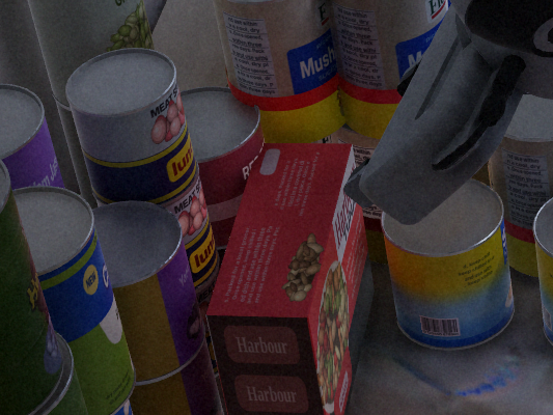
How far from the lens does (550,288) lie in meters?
1.274

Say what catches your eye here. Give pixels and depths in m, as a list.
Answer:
- red food box (266,350): 1.202 m

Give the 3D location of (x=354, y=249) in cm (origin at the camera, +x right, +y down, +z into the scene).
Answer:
(4.7, 2.6, 130.4)

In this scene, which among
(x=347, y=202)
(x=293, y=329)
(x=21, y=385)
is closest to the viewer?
(x=21, y=385)

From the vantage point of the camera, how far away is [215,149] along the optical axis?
1281mm

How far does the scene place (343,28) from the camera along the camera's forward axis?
127.2 cm

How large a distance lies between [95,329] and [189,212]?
158mm

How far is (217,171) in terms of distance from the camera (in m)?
1.280

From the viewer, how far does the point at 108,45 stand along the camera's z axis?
1.366 m

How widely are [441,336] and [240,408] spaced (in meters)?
0.148

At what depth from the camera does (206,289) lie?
1.294m

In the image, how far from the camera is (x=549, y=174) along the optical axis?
1297 mm

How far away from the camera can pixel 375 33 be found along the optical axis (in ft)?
4.140

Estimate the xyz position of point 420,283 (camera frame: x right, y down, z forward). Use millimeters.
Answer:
(87, 46, 1288)

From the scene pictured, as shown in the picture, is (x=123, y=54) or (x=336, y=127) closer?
(x=123, y=54)

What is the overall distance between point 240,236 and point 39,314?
0.887 ft

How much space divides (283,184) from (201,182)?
5.0 centimetres

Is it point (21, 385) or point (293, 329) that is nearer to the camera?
point (21, 385)
